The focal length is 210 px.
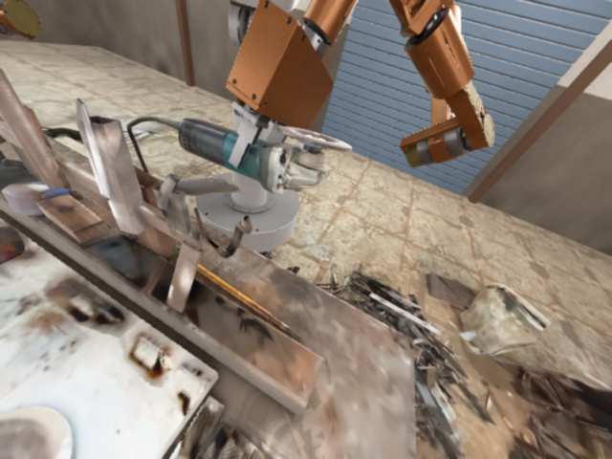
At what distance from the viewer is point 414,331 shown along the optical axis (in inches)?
37.87

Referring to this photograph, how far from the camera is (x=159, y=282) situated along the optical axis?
0.26 metres

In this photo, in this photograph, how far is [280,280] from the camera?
36.2cm

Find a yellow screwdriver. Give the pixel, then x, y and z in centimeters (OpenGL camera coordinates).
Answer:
(216,279), at (-13.8, -7.7, -32.5)

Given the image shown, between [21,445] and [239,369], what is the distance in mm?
169

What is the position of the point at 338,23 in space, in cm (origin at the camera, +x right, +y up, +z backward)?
(3.6, 22.8, -23.3)

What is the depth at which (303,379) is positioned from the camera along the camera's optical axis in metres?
0.22

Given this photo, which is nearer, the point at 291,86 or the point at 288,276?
the point at 291,86

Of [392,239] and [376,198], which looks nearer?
[392,239]

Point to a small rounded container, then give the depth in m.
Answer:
[40, 191], 0.288 m

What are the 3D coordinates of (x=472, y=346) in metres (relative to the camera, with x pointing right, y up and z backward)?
(0.928, -0.652, -1.170)

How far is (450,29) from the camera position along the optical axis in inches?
10.61

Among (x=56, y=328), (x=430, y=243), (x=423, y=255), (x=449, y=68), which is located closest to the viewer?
(x=56, y=328)

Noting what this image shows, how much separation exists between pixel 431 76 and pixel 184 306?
457 millimetres

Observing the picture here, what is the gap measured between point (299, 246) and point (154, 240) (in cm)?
116.1

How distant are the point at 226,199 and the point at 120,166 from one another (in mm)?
907

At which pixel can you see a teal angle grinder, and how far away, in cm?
(268,162), 27.4 cm

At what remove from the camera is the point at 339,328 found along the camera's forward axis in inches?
12.79

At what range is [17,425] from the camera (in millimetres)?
175

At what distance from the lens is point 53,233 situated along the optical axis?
281 millimetres
